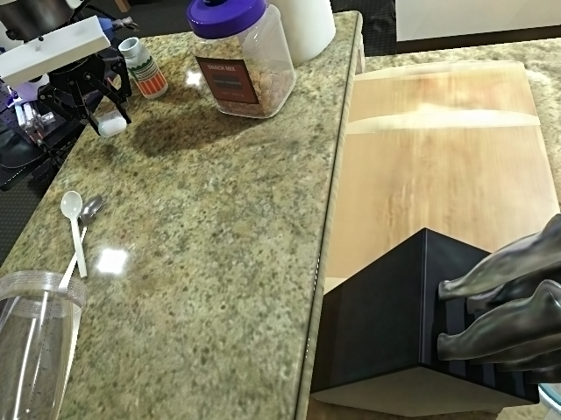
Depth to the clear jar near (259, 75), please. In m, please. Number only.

0.634

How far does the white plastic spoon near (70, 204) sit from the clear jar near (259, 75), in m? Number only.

0.364

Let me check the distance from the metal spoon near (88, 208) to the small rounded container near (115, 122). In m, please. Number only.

0.141

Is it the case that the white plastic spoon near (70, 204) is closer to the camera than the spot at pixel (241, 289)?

No.

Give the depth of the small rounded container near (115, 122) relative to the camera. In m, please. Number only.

0.680

